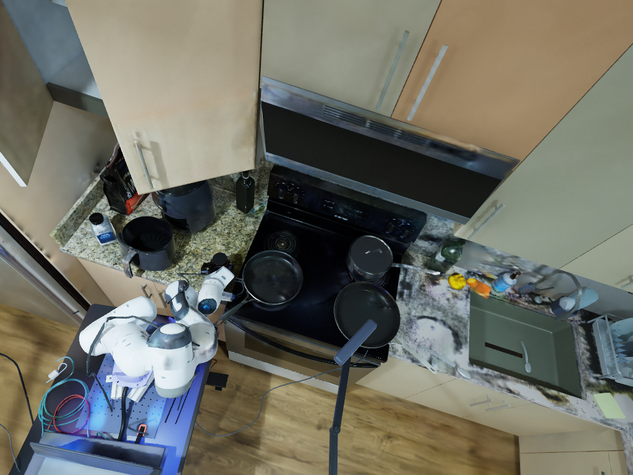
**What distance is there between the green glass bottle @ (442, 261) and the small white container @ (104, 234)? Reply in plain English.**
roughly 1.6 metres

**In this image, is the surface at (500, 357) over 0.9 metres away from the camera? Write 1 for yes and 0 for no.**
1

**Need depth of the large black frying pan @ (280, 279) from the camera. Reply in plain English.**
1.7 metres from the camera.

**Depth reading at the green glass bottle @ (442, 261)? Reply in plain English.**
The green glass bottle @ (442, 261) sits about 1.8 metres away.

**Now find how far the dark pan @ (348, 308) is from the surface at (169, 128). Reply in plain English.**
That's roughly 1.1 metres.

**Depth order question: does the small white container @ (104, 234) come after the surface at (9, 48) going away from the camera? Write 1 for yes and 0 for no.**
1

